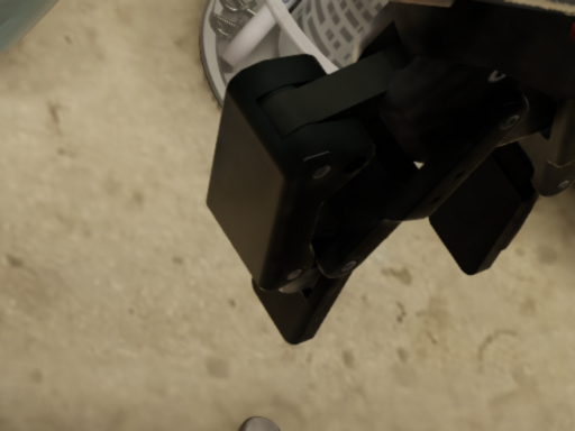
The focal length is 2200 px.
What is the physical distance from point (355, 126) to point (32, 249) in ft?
0.816

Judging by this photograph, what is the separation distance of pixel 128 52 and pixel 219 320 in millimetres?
103

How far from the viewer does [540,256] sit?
78.9 centimetres

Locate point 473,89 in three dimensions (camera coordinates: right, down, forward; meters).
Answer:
(0.040, -0.027, 0.474)

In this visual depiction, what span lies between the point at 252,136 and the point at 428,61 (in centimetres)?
4.0

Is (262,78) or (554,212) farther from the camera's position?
(554,212)

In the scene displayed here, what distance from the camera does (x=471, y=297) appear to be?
2.509ft

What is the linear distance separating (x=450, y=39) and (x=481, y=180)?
0.116 meters

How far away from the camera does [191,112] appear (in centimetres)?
74.9

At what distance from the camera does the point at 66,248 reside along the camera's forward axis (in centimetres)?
69.9

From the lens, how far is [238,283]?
72.2 centimetres

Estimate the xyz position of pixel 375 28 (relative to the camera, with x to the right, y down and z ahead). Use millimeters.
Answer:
(19, -40, 468)

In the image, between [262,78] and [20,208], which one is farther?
[20,208]

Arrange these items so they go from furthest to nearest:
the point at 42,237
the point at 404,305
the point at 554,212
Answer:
the point at 554,212 > the point at 404,305 > the point at 42,237

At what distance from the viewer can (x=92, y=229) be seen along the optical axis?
70.7 centimetres

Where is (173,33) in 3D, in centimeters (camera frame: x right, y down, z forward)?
(-4.0, -6.3, 76.4)

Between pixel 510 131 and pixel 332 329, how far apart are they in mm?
251

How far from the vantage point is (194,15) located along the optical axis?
77.2cm

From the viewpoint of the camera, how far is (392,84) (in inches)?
18.28

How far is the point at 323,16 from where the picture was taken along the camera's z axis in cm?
74.3

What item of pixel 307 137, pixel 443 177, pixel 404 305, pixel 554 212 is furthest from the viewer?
pixel 554 212

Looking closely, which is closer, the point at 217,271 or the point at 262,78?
the point at 262,78

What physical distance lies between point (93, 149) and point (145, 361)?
0.077 meters
